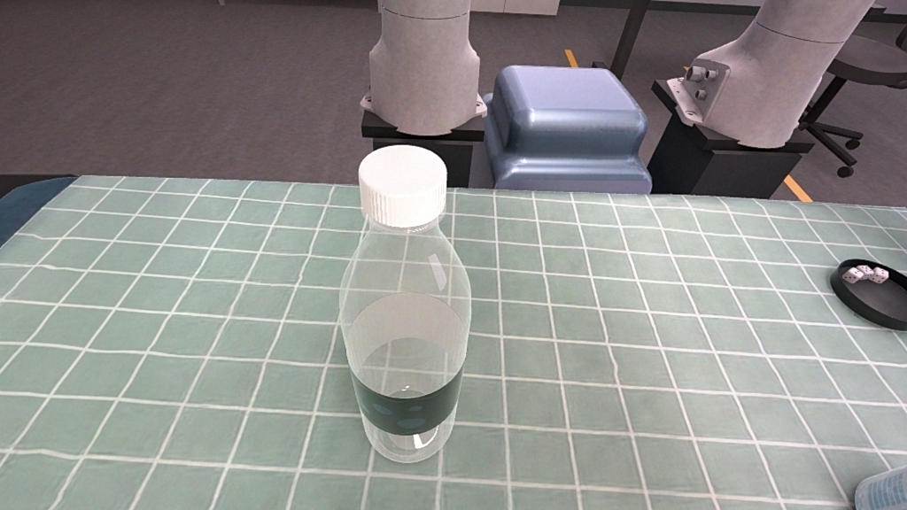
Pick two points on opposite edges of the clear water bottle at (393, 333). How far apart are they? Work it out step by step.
Real size ≈ 5.6 cm
Endpoints: (342, 334), (468, 332)
Size in pixels = √((468 - 342)² + (334 - 332)²) = 126 px
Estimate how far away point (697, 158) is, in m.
0.639
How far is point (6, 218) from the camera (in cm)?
41.5
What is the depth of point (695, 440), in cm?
30.5
